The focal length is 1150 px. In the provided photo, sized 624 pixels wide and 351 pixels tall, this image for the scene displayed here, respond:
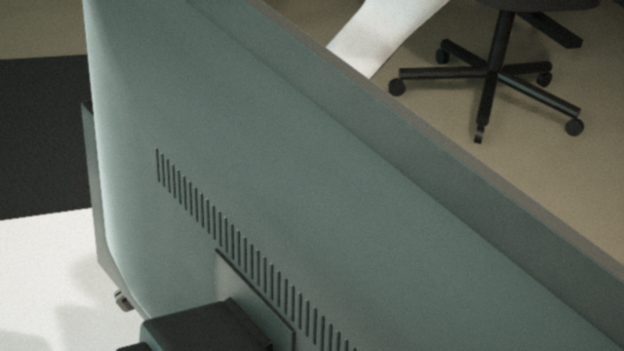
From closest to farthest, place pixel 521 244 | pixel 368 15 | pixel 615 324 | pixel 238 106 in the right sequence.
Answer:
pixel 615 324
pixel 521 244
pixel 238 106
pixel 368 15

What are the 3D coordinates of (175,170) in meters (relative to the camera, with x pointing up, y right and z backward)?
(0.004, -0.107, -0.899)

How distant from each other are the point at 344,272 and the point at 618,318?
0.210 m

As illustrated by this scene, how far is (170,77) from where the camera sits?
2.884ft

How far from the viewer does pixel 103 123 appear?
1.037 metres

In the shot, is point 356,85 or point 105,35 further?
point 105,35

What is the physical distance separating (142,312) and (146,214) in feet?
0.608

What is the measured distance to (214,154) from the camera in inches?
33.02

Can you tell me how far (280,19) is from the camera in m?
0.763

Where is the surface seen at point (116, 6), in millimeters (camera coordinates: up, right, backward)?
(137, -159, -937)

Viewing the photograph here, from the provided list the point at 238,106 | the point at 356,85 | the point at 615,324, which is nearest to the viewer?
the point at 615,324

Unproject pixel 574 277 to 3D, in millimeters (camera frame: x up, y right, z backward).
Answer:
(-51, 132, -581)

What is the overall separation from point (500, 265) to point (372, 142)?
4.80 inches

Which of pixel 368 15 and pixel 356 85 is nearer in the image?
pixel 356 85

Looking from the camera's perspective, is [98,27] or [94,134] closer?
[98,27]

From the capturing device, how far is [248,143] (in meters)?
0.802

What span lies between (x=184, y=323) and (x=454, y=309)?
26.0 cm

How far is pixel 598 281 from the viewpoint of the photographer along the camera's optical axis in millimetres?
567

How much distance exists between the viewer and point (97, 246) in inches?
46.96

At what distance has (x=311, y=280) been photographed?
761 millimetres

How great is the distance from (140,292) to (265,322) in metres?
0.266

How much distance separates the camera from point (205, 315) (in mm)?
853

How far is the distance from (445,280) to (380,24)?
0.673 meters
